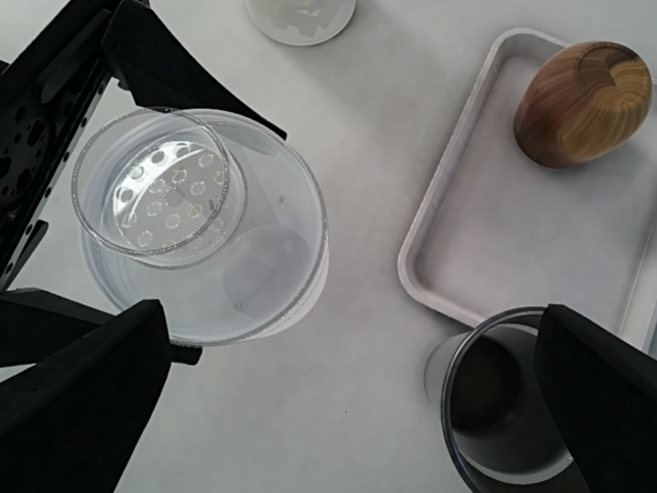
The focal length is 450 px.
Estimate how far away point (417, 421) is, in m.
0.308
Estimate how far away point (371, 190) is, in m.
0.347
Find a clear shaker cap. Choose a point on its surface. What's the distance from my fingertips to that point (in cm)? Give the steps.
Where the fingertips would meet: pixel (353, 332), depth: about 12.2 cm
Clear shaker cap: pixel (249, 237), depth: about 13.1 cm
Ahead = object depth - fingertip depth = 13.1 - 12.2 = 0.9 cm
Right of the fingertips: about -3.0 cm
Down from the fingertips: about -2.5 cm
Straight-line distance = sqrt(ahead^2 + right^2 + down^2) = sqrt(0.9^2 + (-3.0)^2 + (-2.5)^2) = 4.0 cm
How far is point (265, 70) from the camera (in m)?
0.371
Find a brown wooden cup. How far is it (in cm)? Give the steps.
Position in the image: (610, 84)
Edge pixels: (550, 57), (612, 149)
Size in pixels = sqrt((612 - 550)^2 + (149 - 57)^2) = 111 px
Physical size: about 7.3 cm
Distance = focal length * physical size / size in pixels = 450 * 7.3 / 111 = 29.6 cm
